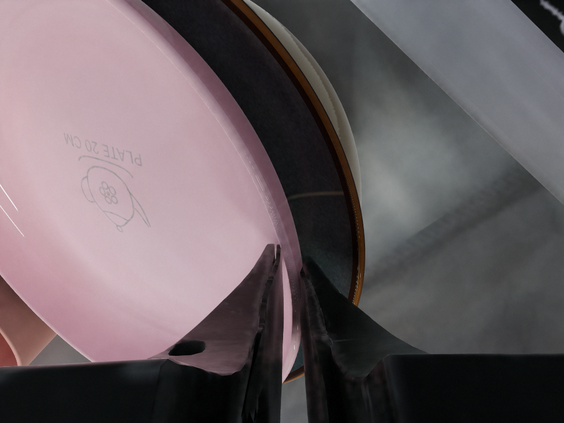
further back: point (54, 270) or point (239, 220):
Point (54, 270)
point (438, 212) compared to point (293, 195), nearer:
Point (293, 195)
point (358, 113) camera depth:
23.0 cm
